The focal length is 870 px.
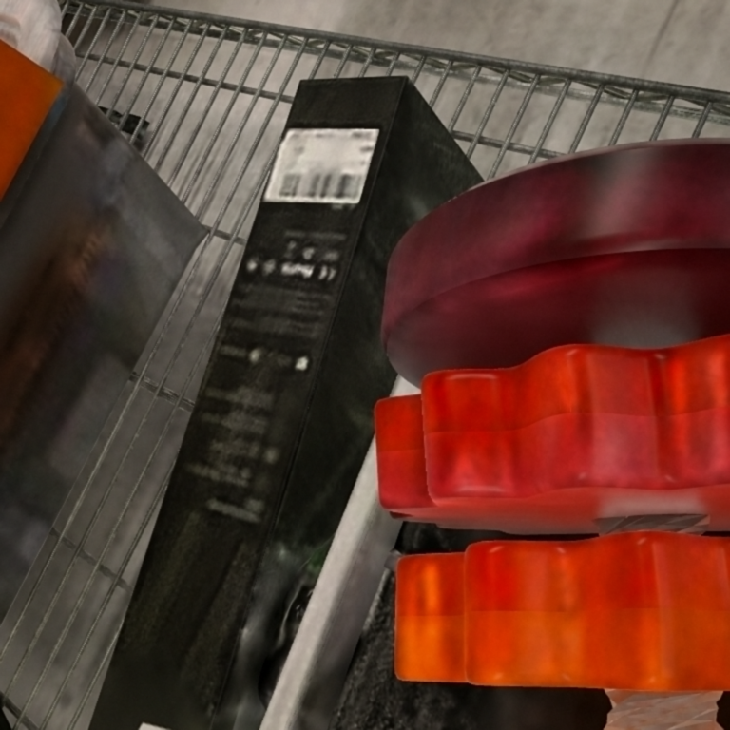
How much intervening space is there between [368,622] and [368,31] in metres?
0.592

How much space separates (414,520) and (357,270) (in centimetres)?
14.8

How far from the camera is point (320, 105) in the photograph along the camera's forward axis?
399 millimetres

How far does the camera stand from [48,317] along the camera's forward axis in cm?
49.4

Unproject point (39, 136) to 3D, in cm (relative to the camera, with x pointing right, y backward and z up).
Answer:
(-15.9, -42.6, 11.2)

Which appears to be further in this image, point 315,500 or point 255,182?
point 255,182

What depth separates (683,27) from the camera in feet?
2.034

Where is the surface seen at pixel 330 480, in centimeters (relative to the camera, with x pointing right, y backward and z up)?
(-1.5, -37.9, -5.0)

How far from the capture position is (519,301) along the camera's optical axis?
20.2cm

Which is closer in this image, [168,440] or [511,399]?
[511,399]

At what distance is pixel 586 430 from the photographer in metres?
0.166

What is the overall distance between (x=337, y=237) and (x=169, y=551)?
15.0 cm

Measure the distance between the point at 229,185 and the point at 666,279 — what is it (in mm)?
651

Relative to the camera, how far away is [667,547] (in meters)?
0.161

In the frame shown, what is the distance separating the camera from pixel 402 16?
752 mm

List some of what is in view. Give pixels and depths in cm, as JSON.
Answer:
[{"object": "red scalloped disc", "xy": [639, 450], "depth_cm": 16.8}]

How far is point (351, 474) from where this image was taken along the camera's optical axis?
0.394 metres

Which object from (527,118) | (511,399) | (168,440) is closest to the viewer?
(511,399)
